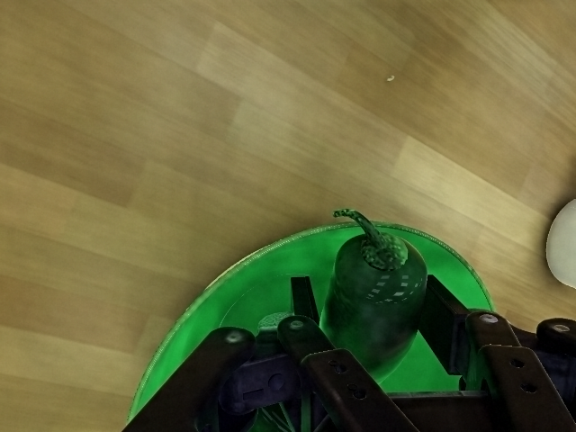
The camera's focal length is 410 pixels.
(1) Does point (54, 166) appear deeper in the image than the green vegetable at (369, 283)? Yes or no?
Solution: Yes
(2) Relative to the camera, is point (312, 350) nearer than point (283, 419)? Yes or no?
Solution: Yes
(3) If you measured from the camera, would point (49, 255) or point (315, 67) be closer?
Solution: Point (49, 255)
